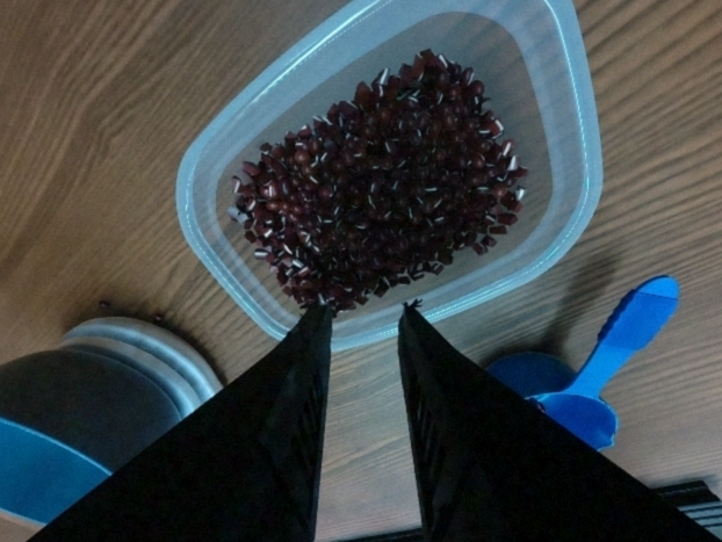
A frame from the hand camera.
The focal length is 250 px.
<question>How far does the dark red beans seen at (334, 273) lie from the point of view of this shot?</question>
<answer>It's roughly 6.1in from the lens.</answer>
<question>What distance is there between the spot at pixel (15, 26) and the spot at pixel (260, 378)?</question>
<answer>Best guess: 10.2in.</answer>
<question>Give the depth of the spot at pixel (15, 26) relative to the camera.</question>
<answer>It's roughly 5.8in from the lens.</answer>
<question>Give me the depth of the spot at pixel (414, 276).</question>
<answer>Approximately 5.3in.</answer>
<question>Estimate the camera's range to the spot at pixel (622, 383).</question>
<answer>The depth is 8.6in.</answer>
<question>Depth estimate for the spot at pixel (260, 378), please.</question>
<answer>The camera is 2.1in from the spot at pixel (260, 378).</answer>
